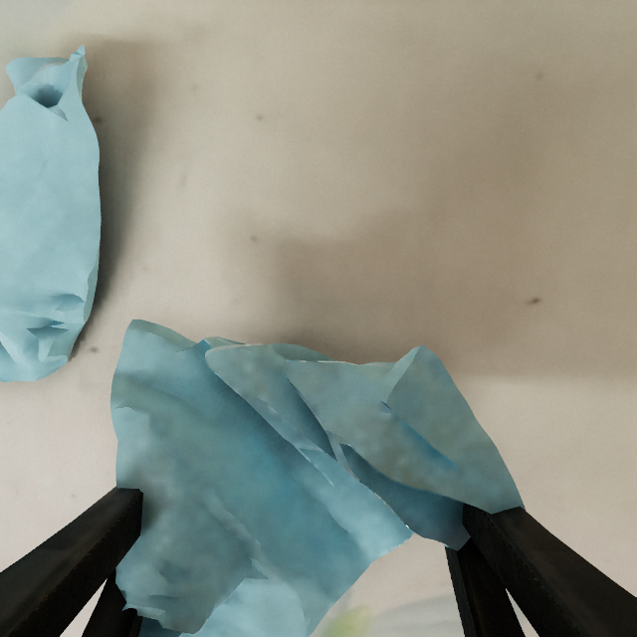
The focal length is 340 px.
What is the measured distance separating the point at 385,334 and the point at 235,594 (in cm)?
7.8

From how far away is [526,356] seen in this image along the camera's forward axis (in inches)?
4.39

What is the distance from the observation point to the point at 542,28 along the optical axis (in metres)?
0.10

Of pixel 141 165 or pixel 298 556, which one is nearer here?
pixel 298 556

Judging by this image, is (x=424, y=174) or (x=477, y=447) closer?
(x=477, y=447)

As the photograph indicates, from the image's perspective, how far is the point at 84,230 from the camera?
0.09m

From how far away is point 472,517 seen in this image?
0.214ft

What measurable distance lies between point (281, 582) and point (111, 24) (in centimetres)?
15.2

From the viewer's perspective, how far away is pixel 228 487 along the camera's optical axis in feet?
0.24

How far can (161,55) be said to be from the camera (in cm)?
9.8

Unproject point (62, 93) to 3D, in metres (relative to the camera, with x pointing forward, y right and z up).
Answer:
(0.080, -0.060, 0.052)

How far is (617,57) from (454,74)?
1.84 inches

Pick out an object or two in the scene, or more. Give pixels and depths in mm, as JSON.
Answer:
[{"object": "light blue paper scrap", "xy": [336, 471], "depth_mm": 84}]

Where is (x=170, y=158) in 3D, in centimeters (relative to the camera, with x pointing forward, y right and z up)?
(10.2, -4.4, 4.8)

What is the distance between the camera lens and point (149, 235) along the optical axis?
0.11 m

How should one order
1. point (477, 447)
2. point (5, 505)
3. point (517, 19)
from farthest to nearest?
point (5, 505) > point (517, 19) > point (477, 447)

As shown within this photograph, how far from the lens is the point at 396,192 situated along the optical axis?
0.341 feet

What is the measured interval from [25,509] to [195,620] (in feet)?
0.31
